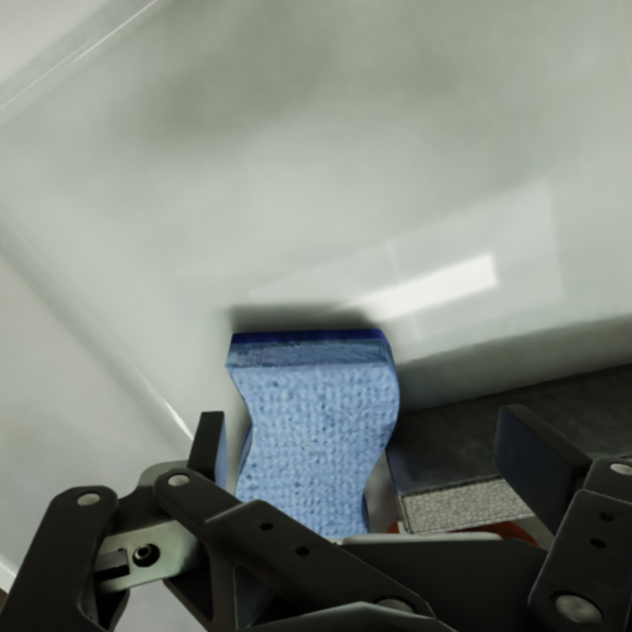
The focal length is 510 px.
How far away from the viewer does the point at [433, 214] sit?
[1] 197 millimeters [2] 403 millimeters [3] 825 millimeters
[1]

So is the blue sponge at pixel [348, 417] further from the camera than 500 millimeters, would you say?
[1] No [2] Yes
[1]

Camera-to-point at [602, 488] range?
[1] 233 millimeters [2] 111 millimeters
[2]

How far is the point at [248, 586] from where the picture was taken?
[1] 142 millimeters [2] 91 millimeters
[2]

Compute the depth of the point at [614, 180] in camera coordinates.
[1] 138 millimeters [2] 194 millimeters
[2]

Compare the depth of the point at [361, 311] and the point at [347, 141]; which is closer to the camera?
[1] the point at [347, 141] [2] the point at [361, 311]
[1]

